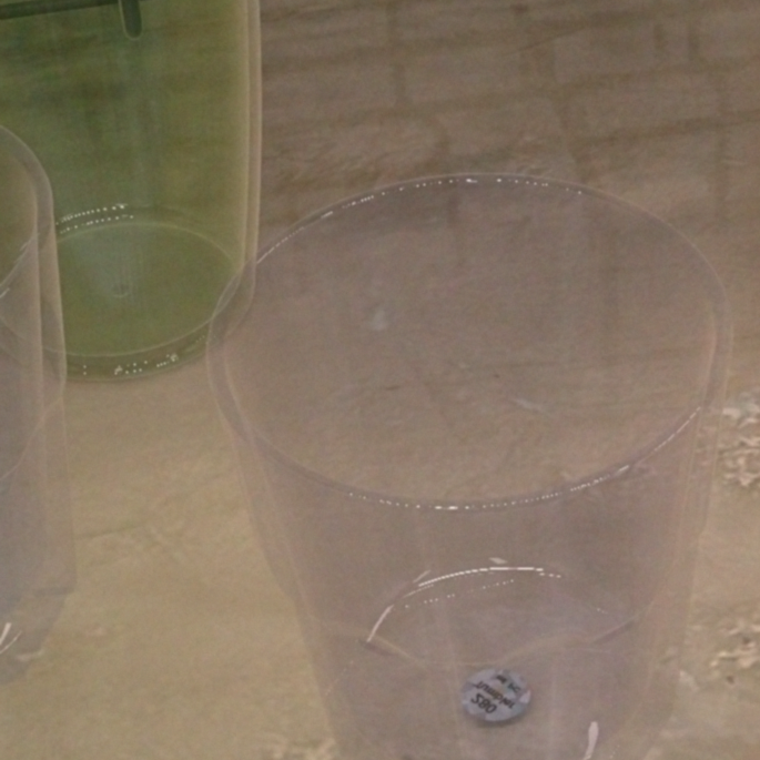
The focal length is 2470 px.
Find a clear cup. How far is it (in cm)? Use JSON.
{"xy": [496, 370], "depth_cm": 44.0}
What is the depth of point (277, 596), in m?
0.47
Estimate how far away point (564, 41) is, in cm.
61.5
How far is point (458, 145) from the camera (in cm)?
58.2
